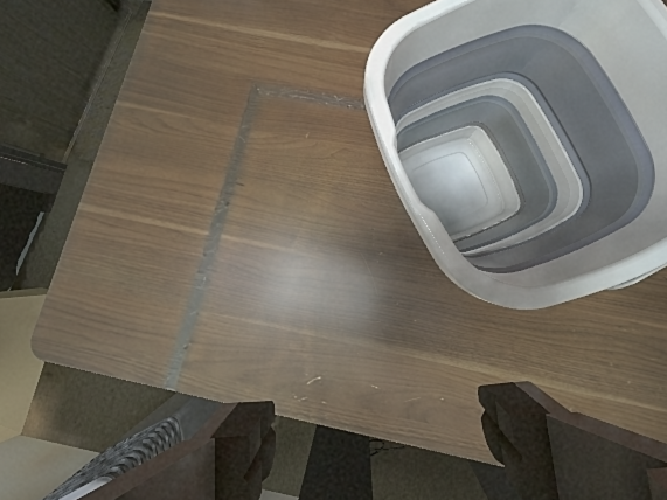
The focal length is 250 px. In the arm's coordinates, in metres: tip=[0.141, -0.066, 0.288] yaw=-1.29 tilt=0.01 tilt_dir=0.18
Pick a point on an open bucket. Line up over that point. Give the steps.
Open bucket: at (551, 99)
Where the gripper would land: (363, 287)
Error right in the picture ≈ 0.215 m
Error up in the picture ≈ 0.194 m
Picture right, in the arm's axes = (cos(yaw), sin(yaw)) = (cos(-1.29), sin(-1.29)) = (0.277, -0.961)
Picture up, in the arm's axes = (-sin(yaw), cos(yaw)) = (0.961, 0.277)
Move = error right × picture right + error up × picture up = 0.215 × (0.277, -0.961) + 0.194 × (0.961, 0.277) = (0.246, -0.153) m
Target = tip + move = (0.141, -0.066) + (0.246, -0.153) = (0.387, -0.219) m
Length of the move = √(0.246² + (-0.153)²) = 0.290 m
Lined up already (within 0.02 m)? 0.290 ≥ 0.02, so no
